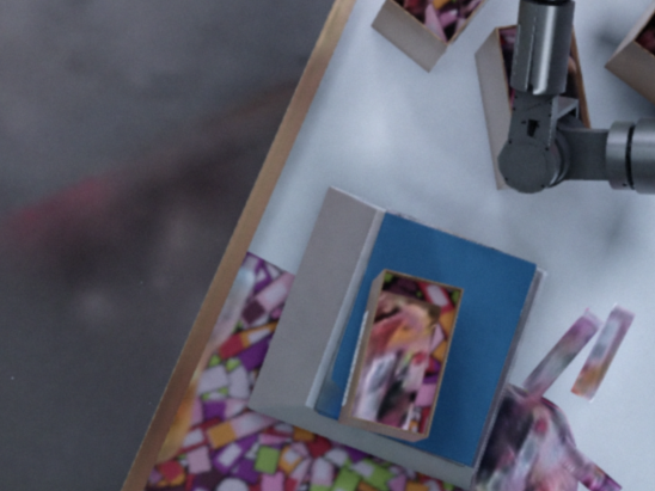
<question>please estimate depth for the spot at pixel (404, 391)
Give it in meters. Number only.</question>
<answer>3.66</answer>
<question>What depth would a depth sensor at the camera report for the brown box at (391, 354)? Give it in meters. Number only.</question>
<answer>3.65</answer>
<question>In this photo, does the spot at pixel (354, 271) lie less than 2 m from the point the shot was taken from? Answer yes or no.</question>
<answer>No</answer>
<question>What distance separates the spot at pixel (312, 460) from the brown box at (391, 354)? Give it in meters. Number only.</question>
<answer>0.29</answer>
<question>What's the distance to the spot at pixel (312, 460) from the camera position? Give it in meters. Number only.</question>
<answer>3.87</answer>
